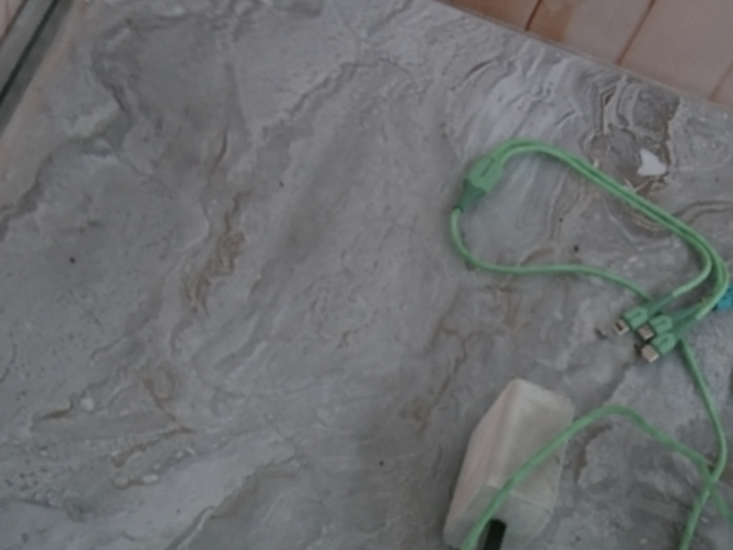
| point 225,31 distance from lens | 648 mm |
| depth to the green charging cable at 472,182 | 623 mm |
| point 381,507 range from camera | 511 mm |
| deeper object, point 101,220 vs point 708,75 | Point 708,75 |
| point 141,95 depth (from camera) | 606 mm |
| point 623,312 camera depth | 614 mm |
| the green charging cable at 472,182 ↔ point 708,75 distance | 264 mm |
